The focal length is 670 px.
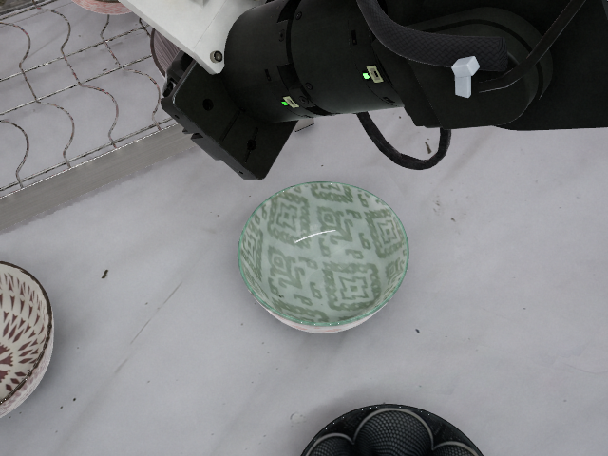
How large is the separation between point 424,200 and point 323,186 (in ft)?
0.338

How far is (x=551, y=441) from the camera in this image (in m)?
0.427

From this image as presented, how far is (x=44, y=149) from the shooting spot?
585 millimetres

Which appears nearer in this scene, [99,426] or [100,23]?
[99,426]

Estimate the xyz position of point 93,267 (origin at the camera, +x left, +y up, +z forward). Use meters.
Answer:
(0.162, -0.030, 0.513)

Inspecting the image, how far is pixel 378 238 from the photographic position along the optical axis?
0.479 metres

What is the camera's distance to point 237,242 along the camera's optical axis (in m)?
0.522

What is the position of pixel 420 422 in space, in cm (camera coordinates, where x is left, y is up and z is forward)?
(-6.7, -11.2, 38.4)

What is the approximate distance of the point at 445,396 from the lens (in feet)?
1.463

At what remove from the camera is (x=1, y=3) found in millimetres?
739

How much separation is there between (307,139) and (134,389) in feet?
0.838

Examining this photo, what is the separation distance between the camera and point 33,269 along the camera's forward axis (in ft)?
1.687

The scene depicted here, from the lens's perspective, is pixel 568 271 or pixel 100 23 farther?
pixel 100 23

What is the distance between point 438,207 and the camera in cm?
53.5

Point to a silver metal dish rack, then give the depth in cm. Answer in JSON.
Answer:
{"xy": [97, 175], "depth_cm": 49.5}

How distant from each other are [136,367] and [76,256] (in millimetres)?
110

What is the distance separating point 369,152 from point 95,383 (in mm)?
286

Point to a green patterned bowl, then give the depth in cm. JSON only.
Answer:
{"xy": [306, 260], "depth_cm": 49.3}

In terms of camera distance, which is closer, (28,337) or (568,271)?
(28,337)
